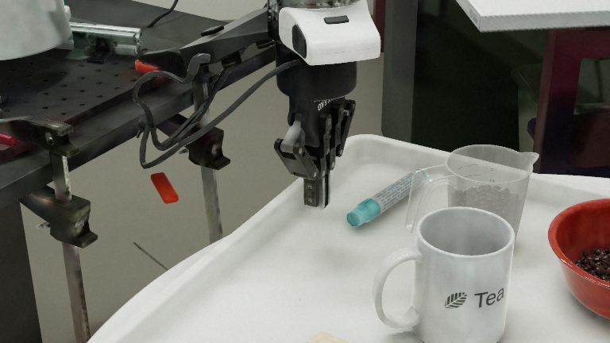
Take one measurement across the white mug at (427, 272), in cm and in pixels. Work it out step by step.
Physical size: about 11.0 cm
Opposite edges: (378, 267), (509, 282)
Apparent size = sqrt((509 - 378)^2 + (282 - 267)^2) = 132 px
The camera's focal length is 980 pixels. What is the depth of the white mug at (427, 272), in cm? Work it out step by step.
Depth = focal length * physical size / apparent size = 980 * 11.0 / 132 = 81.7 cm
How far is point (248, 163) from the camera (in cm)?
274.0
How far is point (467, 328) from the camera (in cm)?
81.8
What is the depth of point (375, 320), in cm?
87.3
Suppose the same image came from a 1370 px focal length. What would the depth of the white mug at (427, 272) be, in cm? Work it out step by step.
Depth = focal length * physical size / apparent size = 1370 * 11.0 / 132 = 114.2 cm
